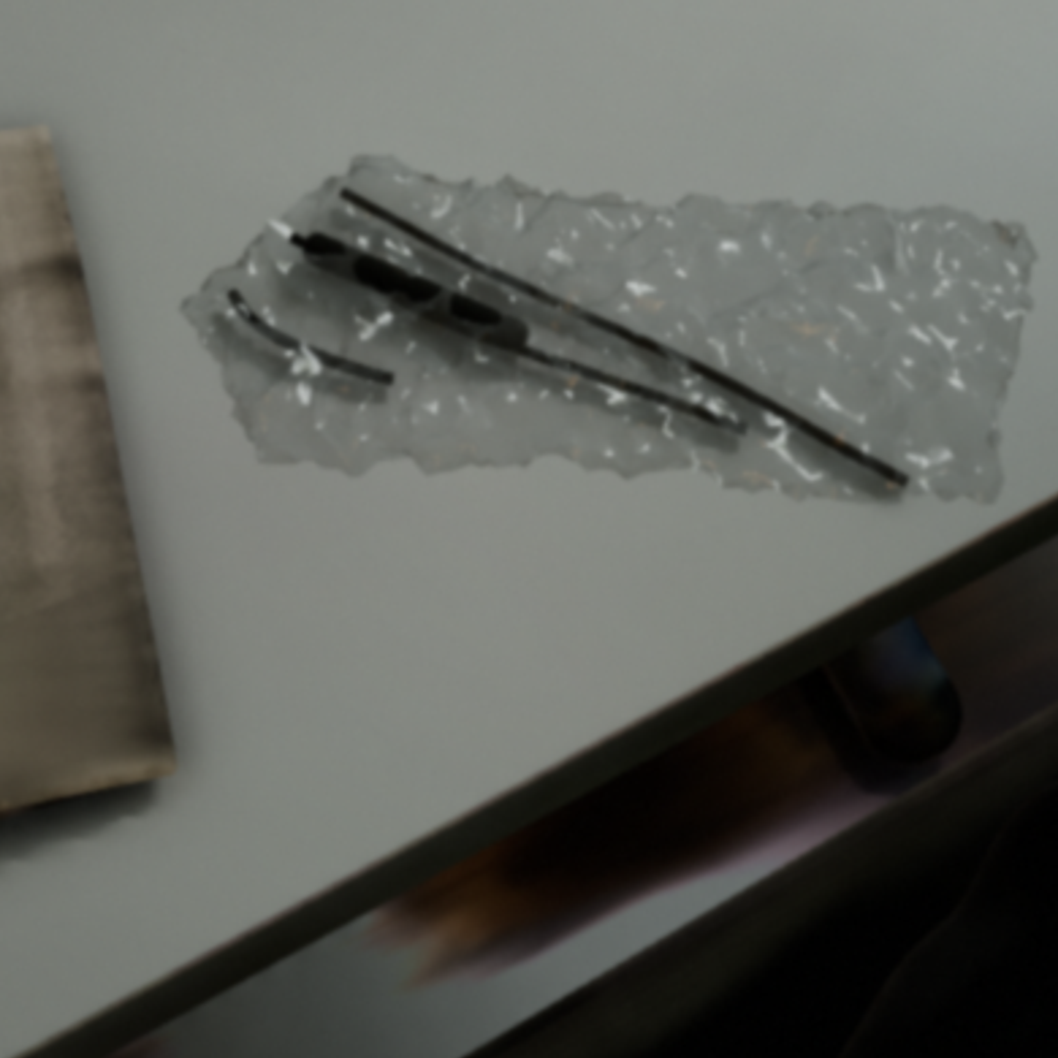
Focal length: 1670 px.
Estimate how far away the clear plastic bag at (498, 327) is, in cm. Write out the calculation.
True size ≈ 19.2 cm
Endpoints: (181, 299), (1014, 373)
Apparent size = √((1014 − 181)² + (373 − 299)²) = 836 px
Depth = focal length × true size / apparent size = 1670 × 19.2 / 836 = 38.4 cm
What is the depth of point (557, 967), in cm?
101.1
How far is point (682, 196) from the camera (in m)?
0.409
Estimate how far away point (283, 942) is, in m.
0.343
